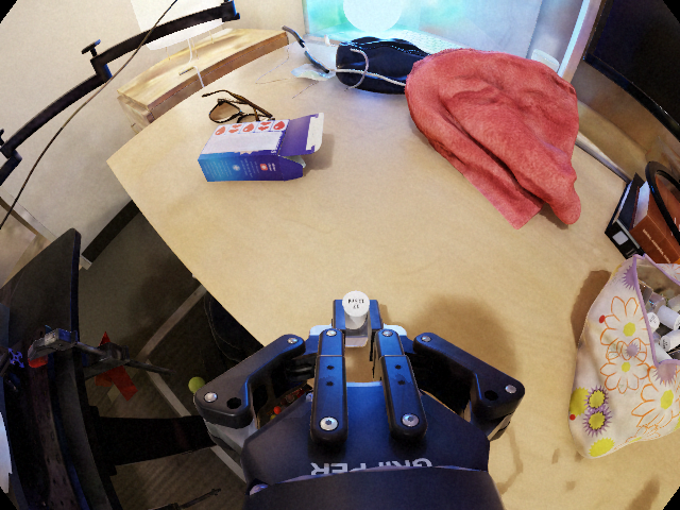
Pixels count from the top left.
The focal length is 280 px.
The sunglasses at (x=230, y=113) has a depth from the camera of 16 inches.
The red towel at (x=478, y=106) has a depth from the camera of 11 inches.
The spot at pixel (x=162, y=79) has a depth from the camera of 26 inches.
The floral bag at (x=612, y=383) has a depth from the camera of 6 inches.
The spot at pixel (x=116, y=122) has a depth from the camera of 36 inches.
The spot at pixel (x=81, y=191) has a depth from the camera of 37 inches.
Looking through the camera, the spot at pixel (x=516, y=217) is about 11 inches away.
